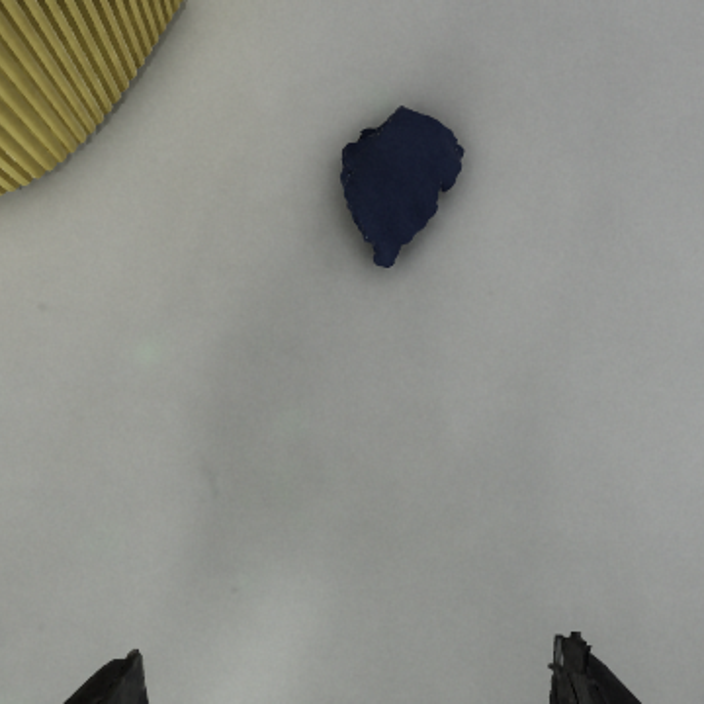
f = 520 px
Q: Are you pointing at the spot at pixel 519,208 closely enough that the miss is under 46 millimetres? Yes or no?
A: no
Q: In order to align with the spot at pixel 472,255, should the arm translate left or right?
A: To reach the spot at pixel 472,255, the hand has to go right.
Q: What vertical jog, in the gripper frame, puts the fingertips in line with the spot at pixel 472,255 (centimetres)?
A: The gripper's vertical error to the spot at pixel 472,255, expressed in its own frame, is 4.9 centimetres up.
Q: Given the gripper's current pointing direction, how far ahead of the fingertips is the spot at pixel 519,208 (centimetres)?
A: Only counting the approach direction, the spot at pixel 519,208 is forward of the fingertip plane by 13.8 centimetres.
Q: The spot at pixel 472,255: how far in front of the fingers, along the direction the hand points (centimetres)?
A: Depth-wise, along the approach, the spot at pixel 472,255 lies in front of the fingers by 12.6 centimetres.
